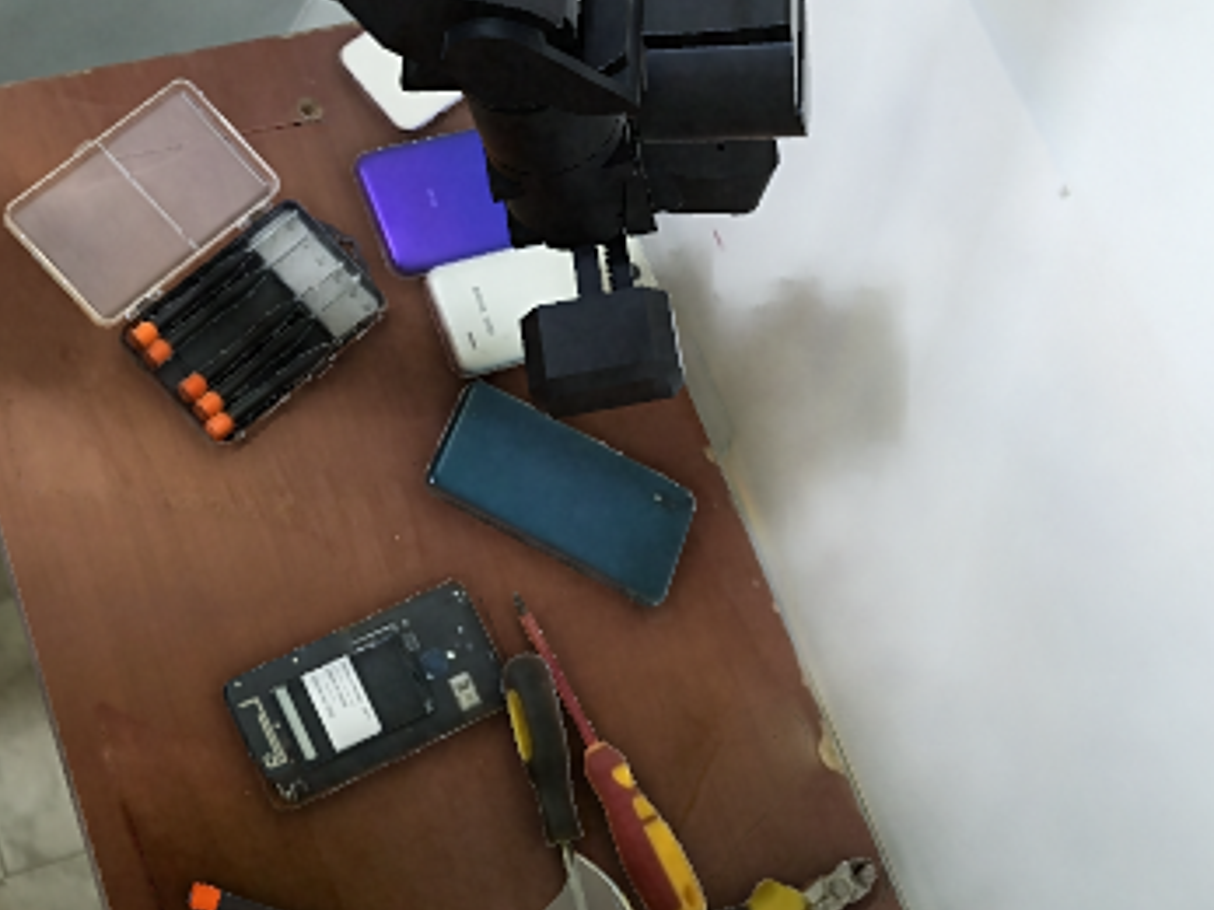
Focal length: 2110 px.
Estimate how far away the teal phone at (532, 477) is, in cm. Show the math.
Real size: about 14.3 cm
Edge pixels: (444, 431), (678, 553)
Size in pixels = sqrt((678 - 444)^2 + (553 - 431)^2) = 264 px
Distance = focal length * real size / size in pixels = 2110 * 14.3 / 264 = 114.3 cm
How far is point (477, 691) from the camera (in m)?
1.076
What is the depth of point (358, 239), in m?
1.170
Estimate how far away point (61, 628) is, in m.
1.035
